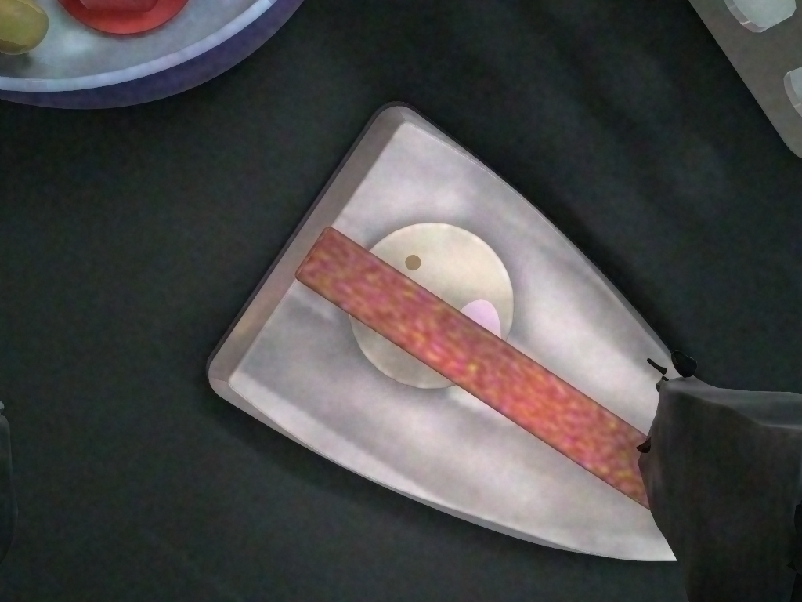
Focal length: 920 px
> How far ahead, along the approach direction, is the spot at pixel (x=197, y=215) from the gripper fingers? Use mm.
129
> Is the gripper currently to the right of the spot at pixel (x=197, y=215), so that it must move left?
Yes
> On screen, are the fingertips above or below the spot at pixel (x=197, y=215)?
Below
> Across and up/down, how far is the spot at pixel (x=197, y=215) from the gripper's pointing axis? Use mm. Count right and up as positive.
(-41, -23)
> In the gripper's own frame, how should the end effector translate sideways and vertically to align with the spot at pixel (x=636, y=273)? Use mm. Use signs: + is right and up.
(63, -38)
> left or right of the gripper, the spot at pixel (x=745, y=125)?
right
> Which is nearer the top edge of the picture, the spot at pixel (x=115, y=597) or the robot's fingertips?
The robot's fingertips
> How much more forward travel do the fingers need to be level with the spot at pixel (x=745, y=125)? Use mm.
146
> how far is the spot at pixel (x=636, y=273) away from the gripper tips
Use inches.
5.9
